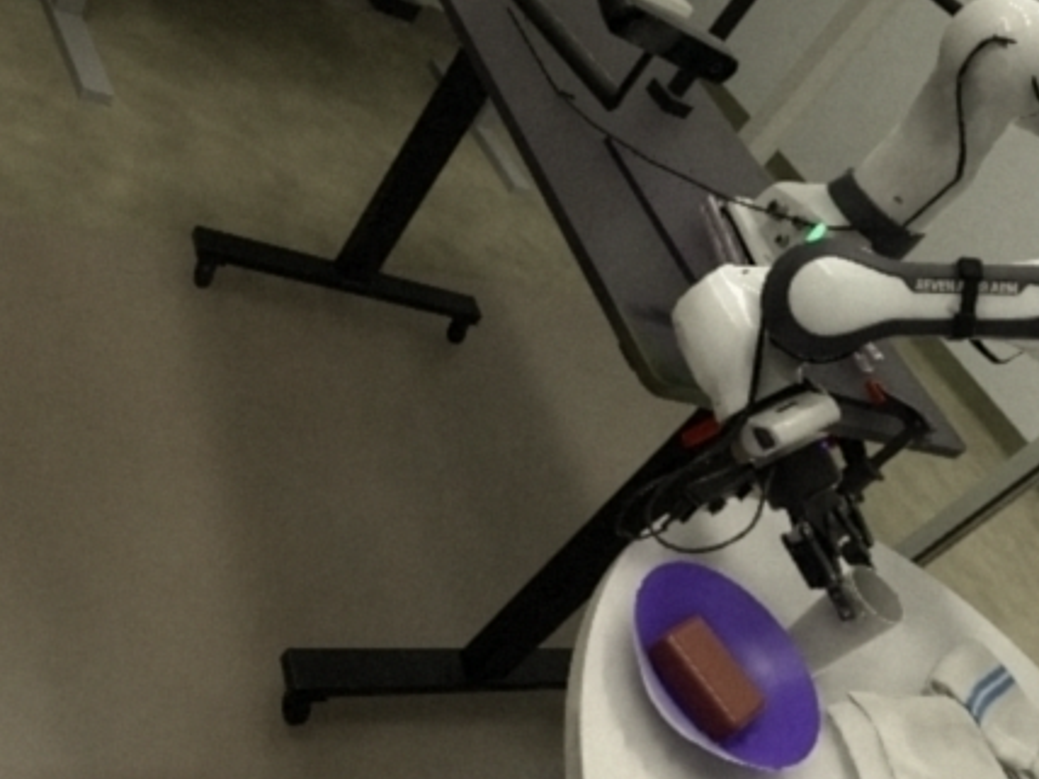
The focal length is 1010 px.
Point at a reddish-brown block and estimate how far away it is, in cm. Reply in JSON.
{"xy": [712, 690], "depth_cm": 85.2}
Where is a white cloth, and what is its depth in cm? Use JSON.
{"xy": [904, 741], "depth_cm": 95.7}
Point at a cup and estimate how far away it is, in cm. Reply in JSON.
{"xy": [814, 622], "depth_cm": 95.9}
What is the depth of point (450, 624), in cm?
182.6
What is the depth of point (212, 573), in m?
1.61
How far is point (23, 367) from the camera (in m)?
1.67
